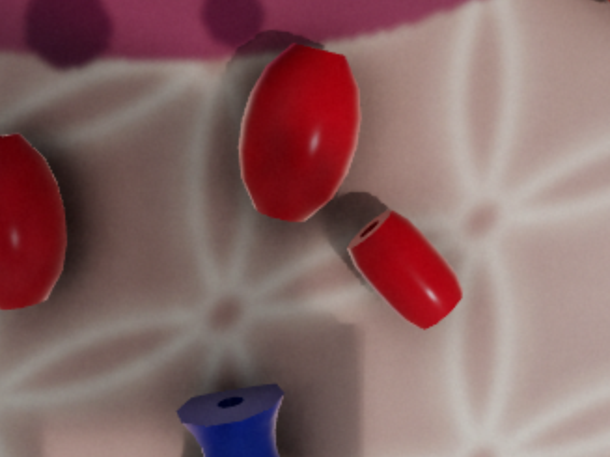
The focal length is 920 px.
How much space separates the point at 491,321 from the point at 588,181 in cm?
2.5

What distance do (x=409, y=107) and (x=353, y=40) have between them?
0.041 feet

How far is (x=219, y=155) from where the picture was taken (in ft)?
0.44

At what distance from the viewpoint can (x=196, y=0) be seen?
13.0 cm

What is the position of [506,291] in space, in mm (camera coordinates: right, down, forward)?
(30, 9, 137)

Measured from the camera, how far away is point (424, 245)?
0.13 m

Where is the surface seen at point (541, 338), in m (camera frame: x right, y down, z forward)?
(0.036, 0.017, 0.138)

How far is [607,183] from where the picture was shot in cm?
13.3

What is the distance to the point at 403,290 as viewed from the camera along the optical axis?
0.413ft

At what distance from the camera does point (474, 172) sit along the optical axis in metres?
0.13

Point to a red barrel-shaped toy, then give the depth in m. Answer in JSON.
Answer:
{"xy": [291, 152], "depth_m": 0.120}

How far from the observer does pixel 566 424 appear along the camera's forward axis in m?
0.14

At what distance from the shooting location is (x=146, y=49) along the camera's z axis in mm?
131

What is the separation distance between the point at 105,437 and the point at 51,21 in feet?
0.21
